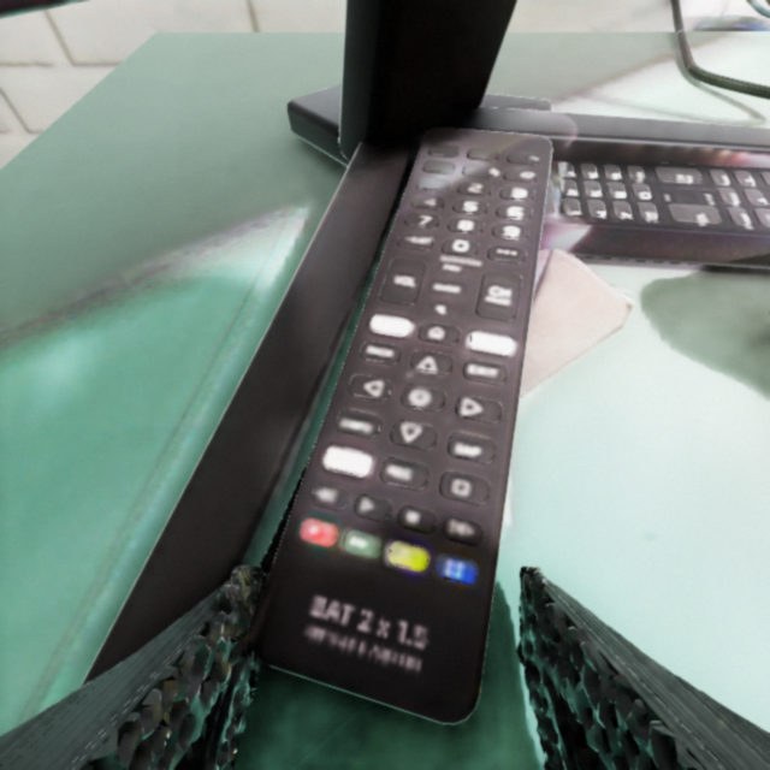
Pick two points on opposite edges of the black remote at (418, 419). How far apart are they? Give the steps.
Actual size ≈ 4.5 cm
Edge pixels: (328, 407), (514, 432)
Apparent size = √((514 - 328)² + (432 - 407)²) = 188 px
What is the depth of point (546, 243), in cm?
16.7
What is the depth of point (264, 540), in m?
0.10
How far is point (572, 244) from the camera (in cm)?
16.6
